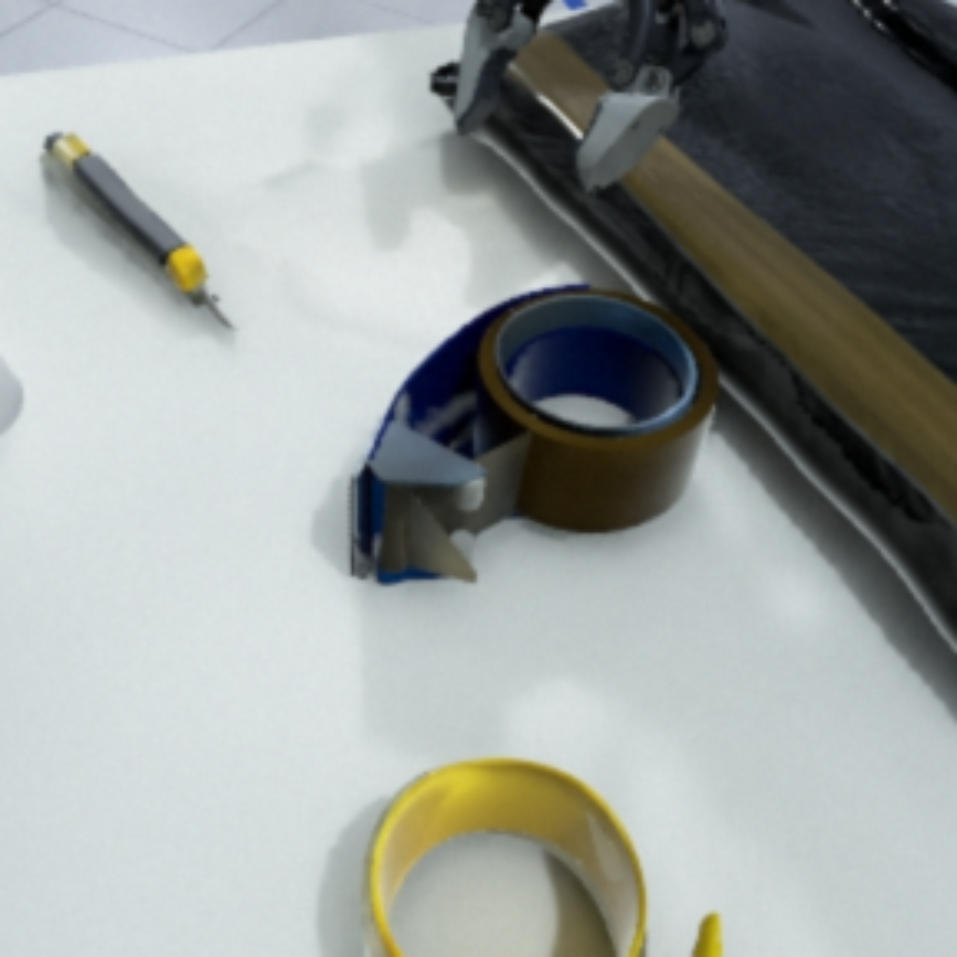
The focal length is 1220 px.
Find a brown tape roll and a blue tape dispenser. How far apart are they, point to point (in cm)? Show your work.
Brown tape roll: at (650, 481), depth ~ 45.9 cm
Blue tape dispenser: at (432, 538), depth ~ 43.9 cm
Gap across the image ~ 8.5 cm
Depth gap = 45.9 - 43.9 = 2.0 cm
Distance = sqrt(gap across the image**2 + depth gap**2) = sqrt(8.5**2 + 2.0**2) = 8.7 cm
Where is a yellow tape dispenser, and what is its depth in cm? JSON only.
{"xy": [501, 806], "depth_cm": 37.3}
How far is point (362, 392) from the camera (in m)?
0.540
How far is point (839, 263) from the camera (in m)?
0.532
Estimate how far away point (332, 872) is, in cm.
38.4
